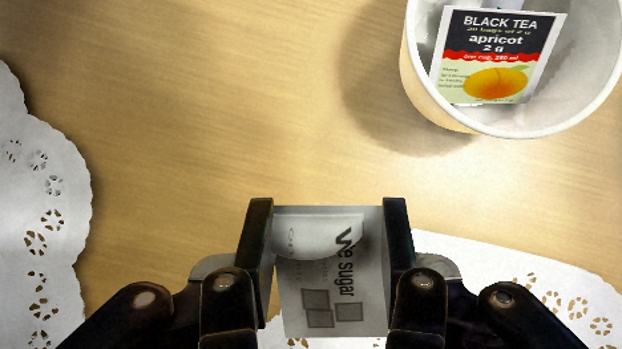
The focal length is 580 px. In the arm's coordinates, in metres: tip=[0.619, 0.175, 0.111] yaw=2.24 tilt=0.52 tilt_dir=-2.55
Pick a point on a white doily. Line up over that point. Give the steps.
White doily: pixel (15, 195)
Spot straight below the gripper: (321, 200)
Gap right in the picture ≈ -0.166 m
Gap up in the picture ≈ 0.003 m
Picture right, in the arm's axes = (cos(yaw), sin(yaw)) = (cos(2.24), sin(2.24)) = (-0.620, 0.784)
Picture up, in the arm's axes = (-sin(yaw), cos(yaw)) = (-0.784, -0.620)
Move = gap right * picture right + gap up * picture up = -0.166 * (-0.620, 0.784) + 0.003 * (-0.784, -0.620) = (0.101, -0.132) m
Target = tip + move = (0.619, 0.175) + (0.101, -0.132) = (0.720, 0.043) m
Distance to move = sqrt(0.101^2 + (-0.132)^2) = 0.166 m
Lined up already (within 0.02 m)? 0.166 >= 0.02, so no
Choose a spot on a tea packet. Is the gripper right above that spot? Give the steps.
Tea packet: pixel (515, 64)
Spot straight below the gripper: (321, 200)
Gap right in the picture ≈ 0.094 m
Gap up in the picture ≈ 0.069 m
Picture right, in the arm's axes = (cos(yaw), sin(yaw)) = (cos(2.24), sin(2.24)) = (-0.620, 0.784)
Picture up, in the arm's axes = (-sin(yaw), cos(yaw)) = (-0.784, -0.620)
Move = gap right * picture right + gap up * picture up = 0.094 * (-0.620, 0.784) + 0.069 * (-0.784, -0.620) = (-0.112, 0.031) m
Target = tip + move = (0.619, 0.175) + (-0.112, 0.031) = (0.507, 0.206) m
Distance to move = sqrt((-0.112)^2 + 0.031^2) = 0.116 m
Lined up (within 0.02 m)? 0.116 >= 0.02, so no
